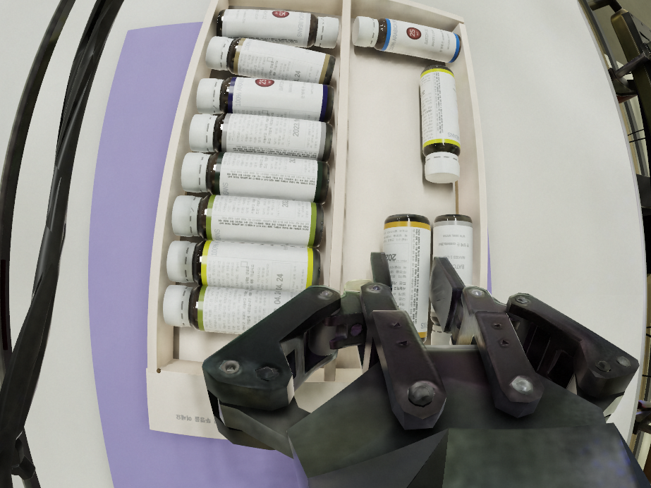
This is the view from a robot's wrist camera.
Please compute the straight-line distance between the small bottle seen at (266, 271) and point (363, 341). 6.3cm
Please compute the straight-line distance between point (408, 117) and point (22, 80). 30.2cm
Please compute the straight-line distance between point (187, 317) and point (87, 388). 9.7cm
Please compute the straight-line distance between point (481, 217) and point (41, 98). 31.6cm
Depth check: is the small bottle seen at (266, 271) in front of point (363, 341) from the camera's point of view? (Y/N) N
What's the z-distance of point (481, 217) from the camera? 18.6cm
